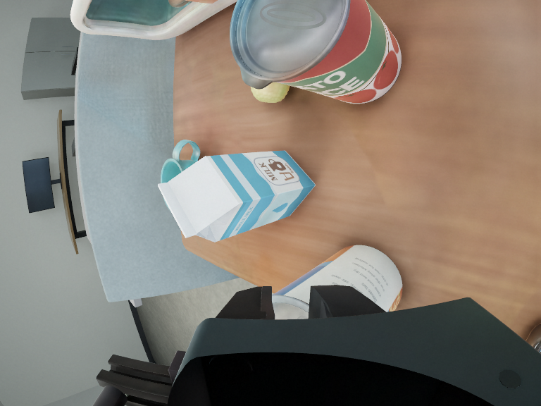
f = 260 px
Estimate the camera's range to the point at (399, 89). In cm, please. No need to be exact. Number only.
14
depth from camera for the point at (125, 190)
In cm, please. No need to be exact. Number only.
40
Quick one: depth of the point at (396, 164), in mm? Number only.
147
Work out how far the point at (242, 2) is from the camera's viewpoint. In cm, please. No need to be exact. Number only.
10
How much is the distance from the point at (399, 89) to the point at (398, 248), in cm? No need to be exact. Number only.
10
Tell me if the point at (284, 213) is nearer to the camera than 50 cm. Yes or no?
Yes
